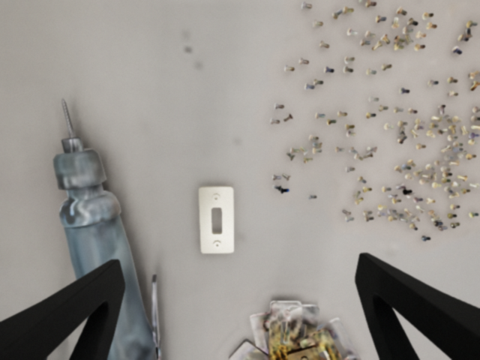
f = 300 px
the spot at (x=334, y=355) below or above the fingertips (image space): Below.
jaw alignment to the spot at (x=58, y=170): Left by 3.9 inches, up by 0.5 inches.
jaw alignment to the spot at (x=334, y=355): Right by 2.7 inches, down by 5.1 inches.
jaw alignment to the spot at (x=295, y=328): Right by 1.6 inches, down by 4.4 inches.
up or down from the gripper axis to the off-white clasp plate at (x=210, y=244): Down.
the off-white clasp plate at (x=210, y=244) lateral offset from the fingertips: Left by 0.7 inches.
